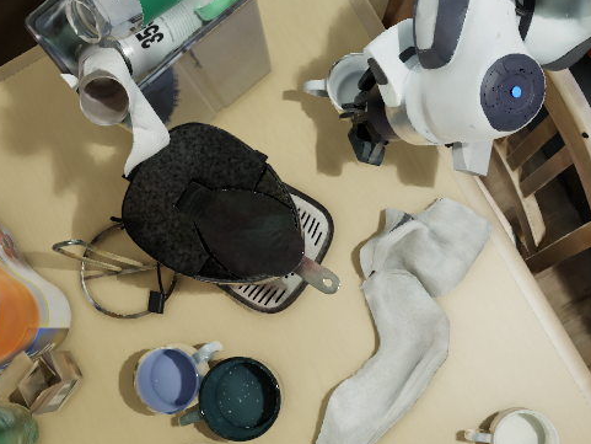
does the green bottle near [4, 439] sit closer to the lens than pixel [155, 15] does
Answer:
No.
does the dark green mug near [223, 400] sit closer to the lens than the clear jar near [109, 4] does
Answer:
No.
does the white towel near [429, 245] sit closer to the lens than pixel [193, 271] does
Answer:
No.
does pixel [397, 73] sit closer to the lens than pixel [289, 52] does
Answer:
Yes.
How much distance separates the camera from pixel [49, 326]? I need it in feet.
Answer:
Around 4 ft.
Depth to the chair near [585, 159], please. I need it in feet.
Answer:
Around 4 ft.
